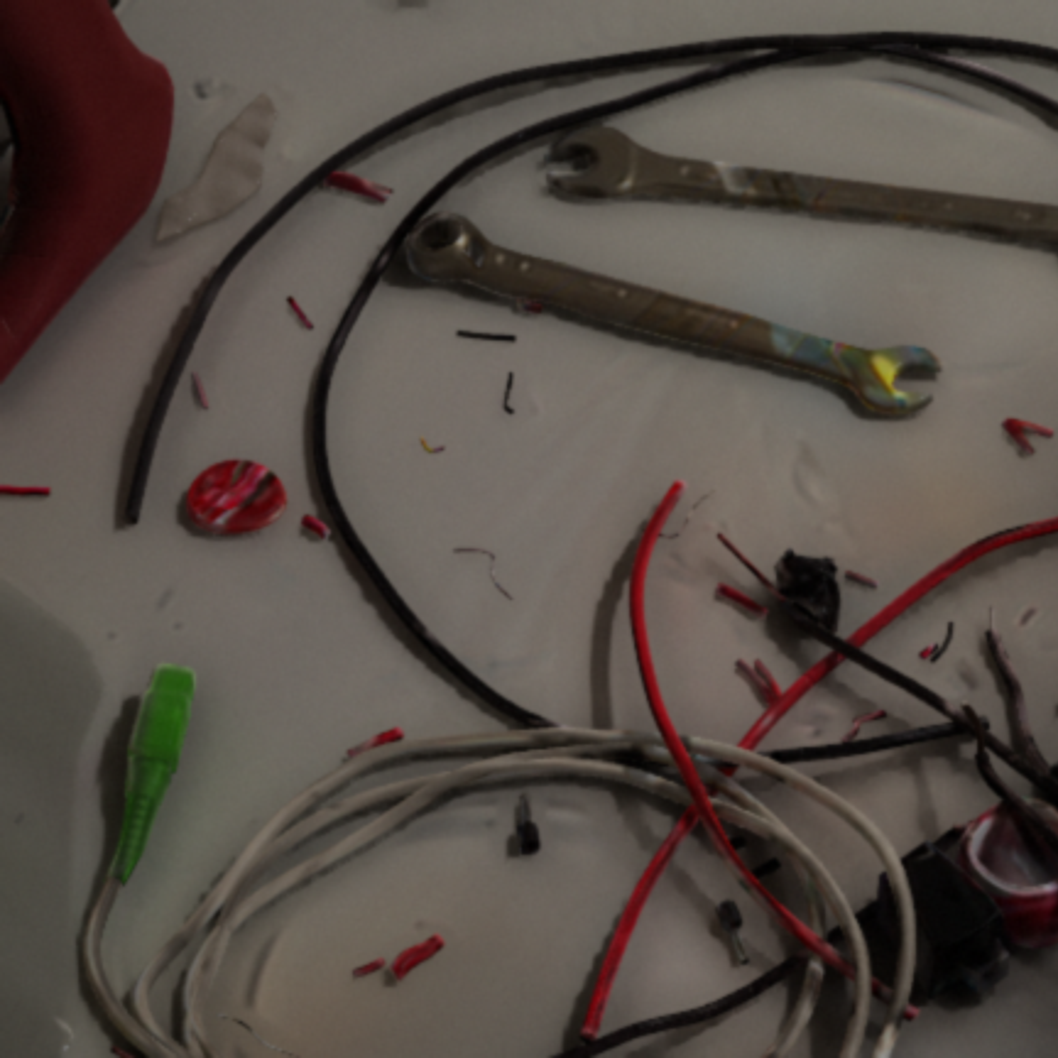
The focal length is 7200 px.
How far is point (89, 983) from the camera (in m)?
1.46
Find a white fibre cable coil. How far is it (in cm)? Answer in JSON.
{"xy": [157, 770], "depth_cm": 149.0}
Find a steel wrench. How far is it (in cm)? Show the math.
Pixel: (831, 363)
Edge pixels: (409, 236), (896, 378)
Apparent size = √((896 - 409)² + (378 - 236)²) = 507 px
Physical size ≈ 11.8 cm
Depth = focal length · physical size / apparent size = 7200 · 11.8 / 507 = 167.6 cm
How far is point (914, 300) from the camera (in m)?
1.60
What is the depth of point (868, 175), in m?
1.63
